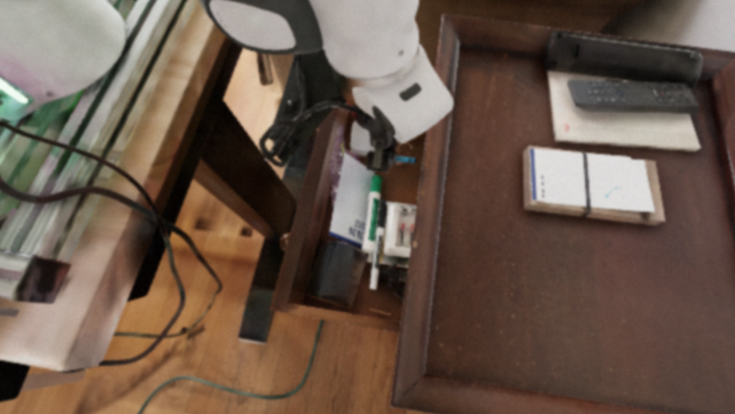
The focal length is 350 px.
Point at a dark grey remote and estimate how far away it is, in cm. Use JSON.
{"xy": [658, 98], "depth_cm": 46.2}
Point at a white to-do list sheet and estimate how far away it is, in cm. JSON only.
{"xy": [355, 220], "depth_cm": 51.8}
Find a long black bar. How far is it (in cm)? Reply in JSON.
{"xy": [623, 58], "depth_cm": 47.6}
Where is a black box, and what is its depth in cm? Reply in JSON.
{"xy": [336, 265], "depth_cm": 47.2}
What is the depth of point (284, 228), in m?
0.931
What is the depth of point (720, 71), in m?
0.496
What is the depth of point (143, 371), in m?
0.945
